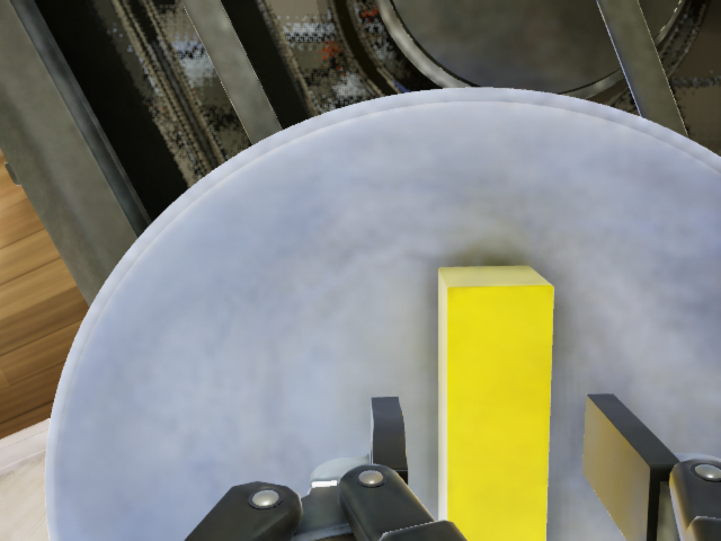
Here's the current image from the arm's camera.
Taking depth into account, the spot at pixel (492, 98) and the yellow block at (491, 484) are ten centimetres apart.
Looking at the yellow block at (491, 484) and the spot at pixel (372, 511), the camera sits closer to the spot at pixel (372, 511).
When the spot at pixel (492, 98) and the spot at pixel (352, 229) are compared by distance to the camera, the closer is the spot at pixel (492, 98).
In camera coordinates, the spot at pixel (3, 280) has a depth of one hundred seventeen centimetres.
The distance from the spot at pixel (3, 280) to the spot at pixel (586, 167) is one hundred twenty-three centimetres.
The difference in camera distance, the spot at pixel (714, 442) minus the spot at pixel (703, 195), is four centimetres.
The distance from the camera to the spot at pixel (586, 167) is fifteen centimetres.
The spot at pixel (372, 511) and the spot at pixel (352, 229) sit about nine centimetres from each other.
